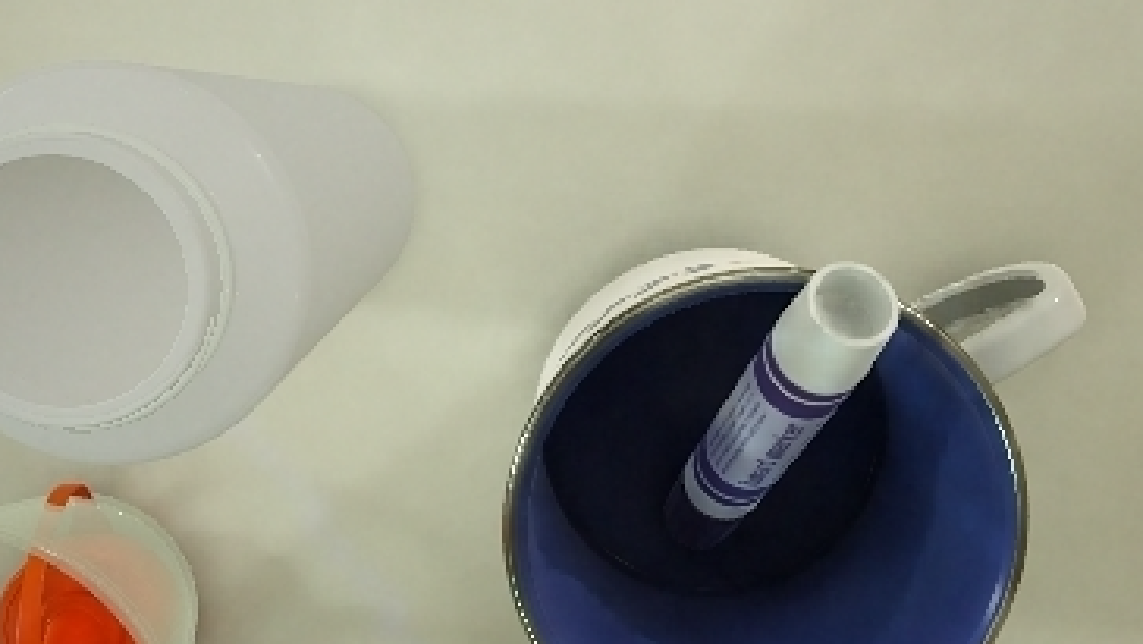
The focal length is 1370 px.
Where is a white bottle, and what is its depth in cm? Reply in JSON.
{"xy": [249, 230], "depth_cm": 17.4}
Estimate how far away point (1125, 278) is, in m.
0.335
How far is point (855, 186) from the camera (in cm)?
33.0
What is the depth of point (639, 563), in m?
0.339
